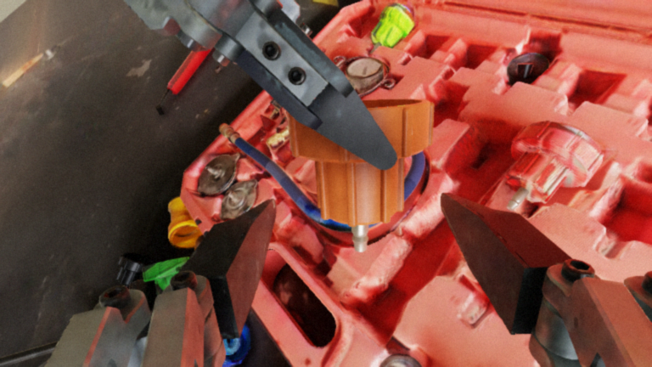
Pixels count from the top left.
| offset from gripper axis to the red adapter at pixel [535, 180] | 156 millimetres to the right, 37 millimetres down |
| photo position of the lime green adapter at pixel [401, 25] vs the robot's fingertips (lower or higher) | higher |
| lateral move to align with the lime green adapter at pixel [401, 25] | 84 millimetres to the right |
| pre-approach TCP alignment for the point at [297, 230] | 55 millimetres to the left, 139 millimetres down |
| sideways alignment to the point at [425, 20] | 121 millimetres to the right |
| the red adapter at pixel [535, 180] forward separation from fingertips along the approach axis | 123 millimetres |
